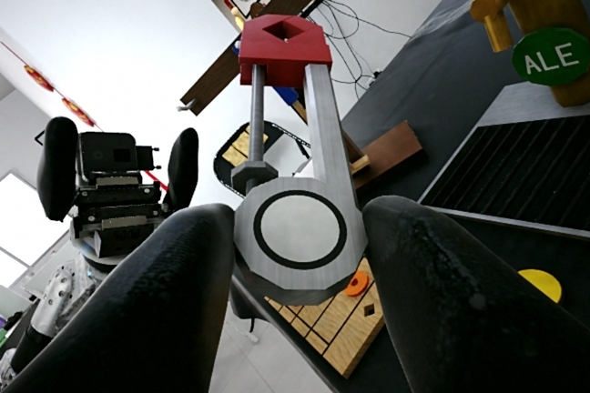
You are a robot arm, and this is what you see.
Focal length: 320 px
| L/R of the beer tap near x=580, y=81 w.r.t. gripper | right |
| camera-to-beer tap near x=580, y=81 distance | 22 cm |
| the beer tap near x=580, y=81 vertical offset from gripper line, tool frame | 3 cm up |
